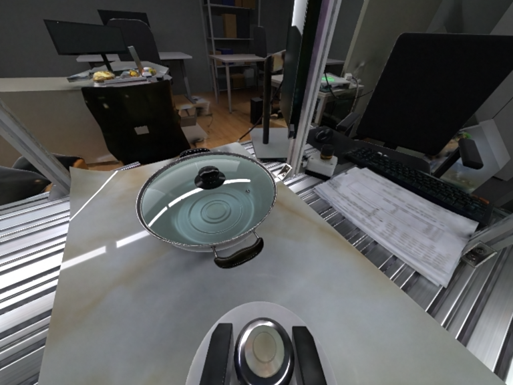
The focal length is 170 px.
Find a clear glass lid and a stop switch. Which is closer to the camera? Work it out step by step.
Clear glass lid: pixel (182, 195), depth ≈ 30.7 cm
Stop switch: pixel (328, 162), depth ≈ 49.0 cm
Depths: 30.7 < 49.0
Answer: clear glass lid
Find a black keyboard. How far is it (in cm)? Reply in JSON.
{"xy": [467, 208], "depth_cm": 41.3}
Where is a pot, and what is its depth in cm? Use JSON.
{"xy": [234, 259], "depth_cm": 24.2}
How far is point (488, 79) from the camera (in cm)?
78.9
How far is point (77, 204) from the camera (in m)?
0.405
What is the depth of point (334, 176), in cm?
54.0
